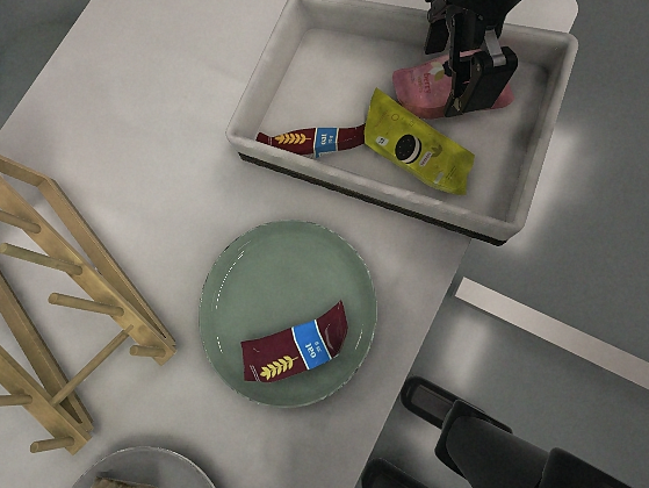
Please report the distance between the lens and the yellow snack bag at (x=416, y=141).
That's 0.367 meters.
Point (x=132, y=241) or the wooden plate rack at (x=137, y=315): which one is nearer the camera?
The wooden plate rack at (x=137, y=315), it seems.
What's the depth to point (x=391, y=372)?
Roughly 0.353 meters.
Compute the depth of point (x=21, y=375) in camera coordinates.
Around 0.358 meters.
